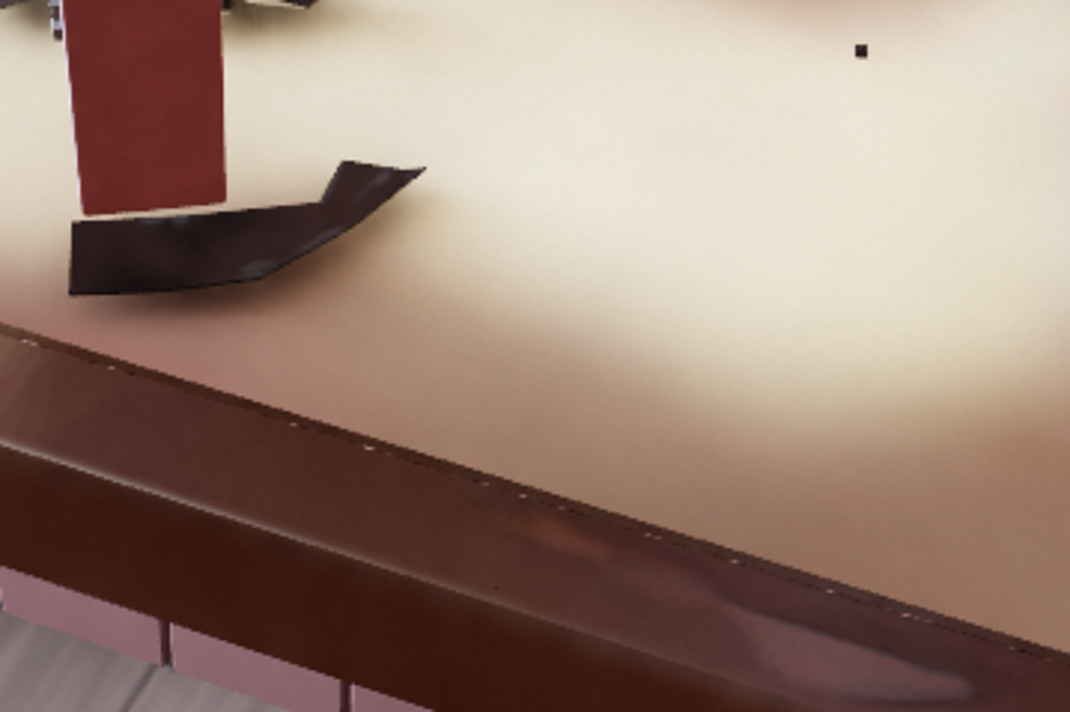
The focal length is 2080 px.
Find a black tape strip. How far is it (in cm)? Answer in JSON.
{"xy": [189, 251], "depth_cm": 31.2}
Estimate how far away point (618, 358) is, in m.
0.31
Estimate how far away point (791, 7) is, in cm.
37.4
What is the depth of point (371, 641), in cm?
29.0
